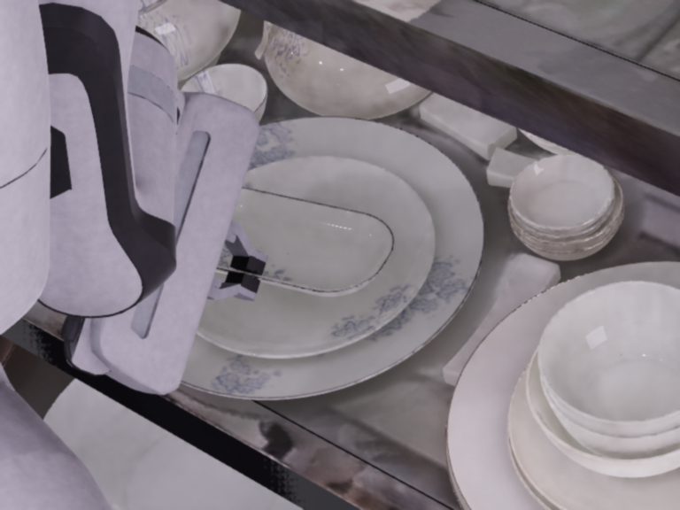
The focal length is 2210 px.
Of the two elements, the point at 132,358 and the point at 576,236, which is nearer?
the point at 132,358

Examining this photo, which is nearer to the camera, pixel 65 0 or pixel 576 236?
pixel 65 0

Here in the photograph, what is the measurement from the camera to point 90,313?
1278mm

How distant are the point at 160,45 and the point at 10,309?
38.3 cm

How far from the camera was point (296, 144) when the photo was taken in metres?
1.656

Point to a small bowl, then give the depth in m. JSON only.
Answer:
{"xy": [553, 197], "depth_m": 1.561}

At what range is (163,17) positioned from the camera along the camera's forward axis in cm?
167.6

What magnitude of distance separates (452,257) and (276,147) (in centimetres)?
18.4

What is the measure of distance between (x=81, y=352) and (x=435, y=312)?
25.2 cm

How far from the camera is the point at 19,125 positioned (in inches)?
36.01

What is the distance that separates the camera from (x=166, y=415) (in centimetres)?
156.3

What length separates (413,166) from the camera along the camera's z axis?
1.620 m

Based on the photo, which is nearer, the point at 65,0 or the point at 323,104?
the point at 65,0

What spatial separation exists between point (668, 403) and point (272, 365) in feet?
0.943

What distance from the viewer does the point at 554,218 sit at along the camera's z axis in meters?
1.546

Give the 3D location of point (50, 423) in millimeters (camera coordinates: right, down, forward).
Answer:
(-257, 150, 1960)

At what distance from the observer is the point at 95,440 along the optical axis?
1.976 meters

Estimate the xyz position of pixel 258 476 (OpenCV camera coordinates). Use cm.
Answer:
(-5.7, 15.3, 152.8)
